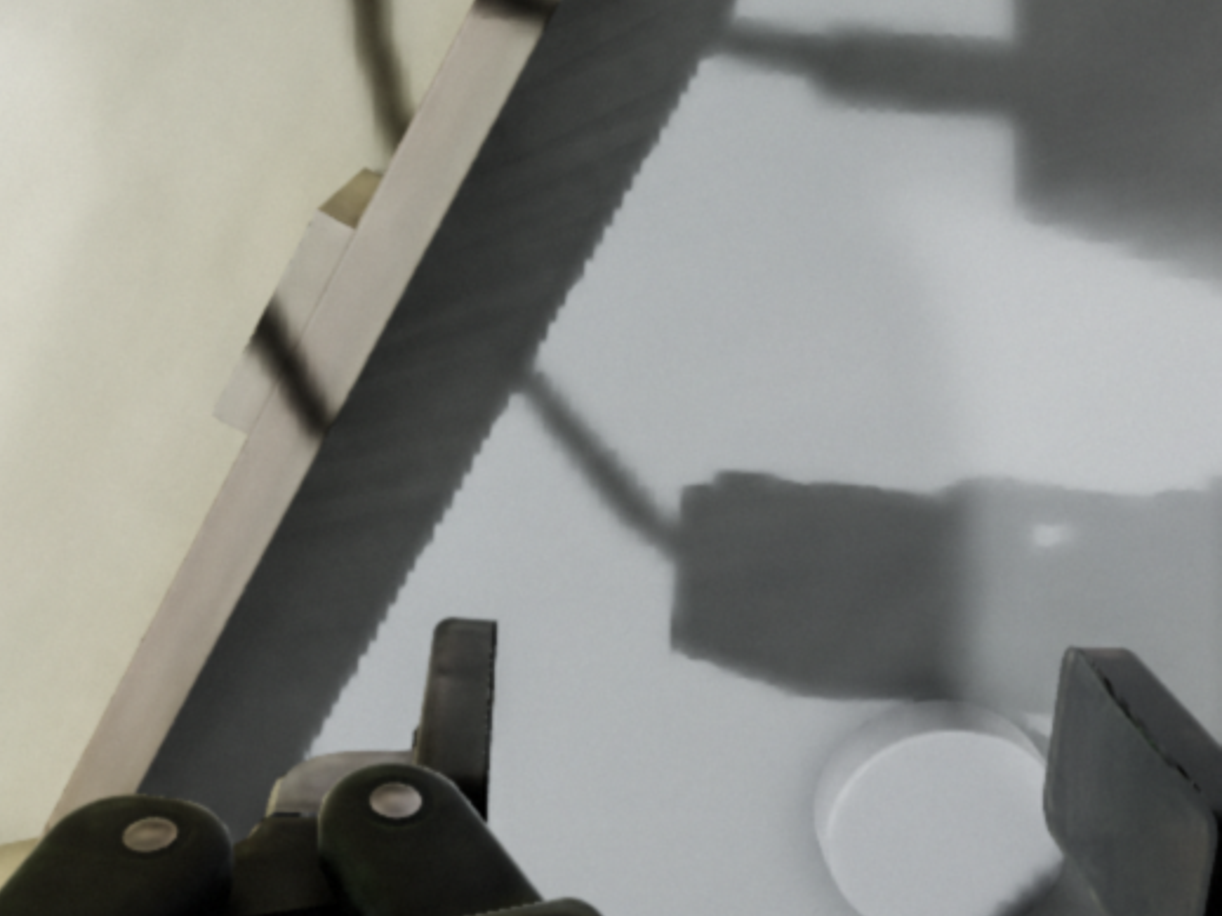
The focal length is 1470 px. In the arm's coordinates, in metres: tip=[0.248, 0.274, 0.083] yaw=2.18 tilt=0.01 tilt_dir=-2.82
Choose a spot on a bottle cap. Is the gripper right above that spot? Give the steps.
Bottle cap: at (912, 822)
Where the gripper would land: (692, 481)
Offset right in the image ≈ 0.039 m
Offset up in the image ≈ -0.054 m
Image right, in the arm's axes = (cos(yaw), sin(yaw)) = (cos(2.18), sin(2.18)) = (-0.572, 0.820)
Image up, in the arm's axes = (-sin(yaw), cos(yaw)) = (-0.820, -0.572)
Move = offset right × image right + offset up × image up = 0.039 × (-0.572, 0.820) + (-0.054) × (-0.820, -0.572) = (0.022, 0.063) m
Target = tip + move = (0.248, 0.274) + (0.022, 0.063) = (0.270, 0.337) m
Length of the move = √(0.022² + 0.063²) = 0.067 m
Lined up (within 0.02 m)? 0.067 ≥ 0.02, so no
